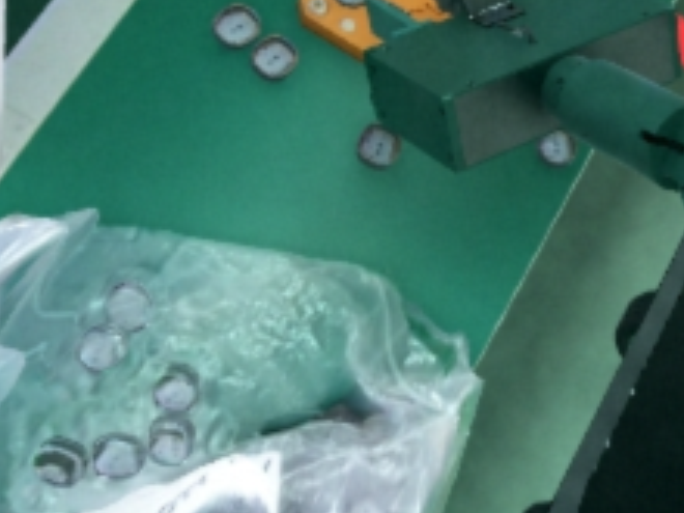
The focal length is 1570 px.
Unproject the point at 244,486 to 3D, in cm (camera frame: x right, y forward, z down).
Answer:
(-5.1, 83.8, 12.1)

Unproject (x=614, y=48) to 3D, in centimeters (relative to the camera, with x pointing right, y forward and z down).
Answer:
(14.5, 83.2, -11.2)

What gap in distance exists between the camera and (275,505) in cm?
87.6

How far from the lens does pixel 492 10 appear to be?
2.866 feet

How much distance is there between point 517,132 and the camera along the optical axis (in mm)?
824

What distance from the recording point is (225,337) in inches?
36.67

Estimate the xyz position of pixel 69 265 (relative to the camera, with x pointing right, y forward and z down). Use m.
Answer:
(-0.149, 0.912, 0.006)

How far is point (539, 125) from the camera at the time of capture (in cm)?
82.9

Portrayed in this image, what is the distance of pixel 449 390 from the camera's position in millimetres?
927

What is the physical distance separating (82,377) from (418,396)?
7.42 inches

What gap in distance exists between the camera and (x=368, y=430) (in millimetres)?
917

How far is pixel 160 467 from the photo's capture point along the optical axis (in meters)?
0.90

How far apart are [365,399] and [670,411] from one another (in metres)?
0.51

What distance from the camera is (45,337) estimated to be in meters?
0.90
